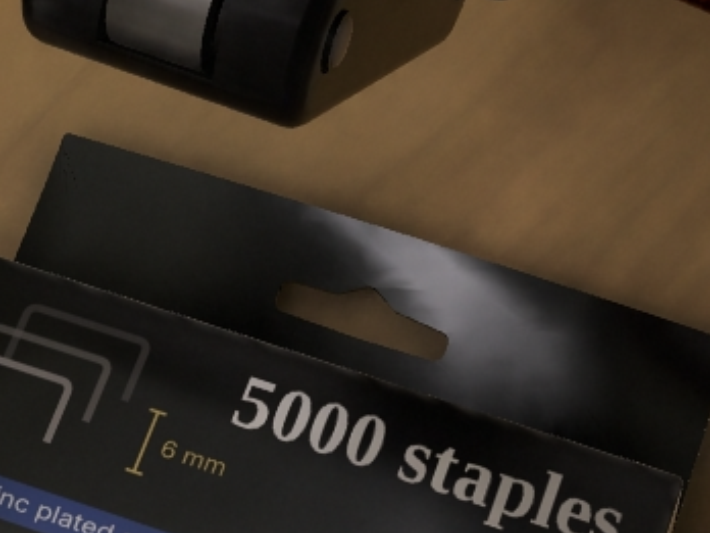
What is the Euclidean distance between the black box at pixel <5, 454> and point <123, 62>? [m] Just the number.

0.132

Tell me the distance between point <560, 297> and point <694, 354>. [m] Just the number.

0.022

Estimate the distance between the camera and the black box at pixel <5, 454>. [m] Just the number.

0.336

How much distance lies between point <641, 3> and point <700, 148>, point to point? [m] Just the number.

0.027

I'd like to know the distance between point <105, 407> and point <386, 117>. [m] Just the number.

0.077

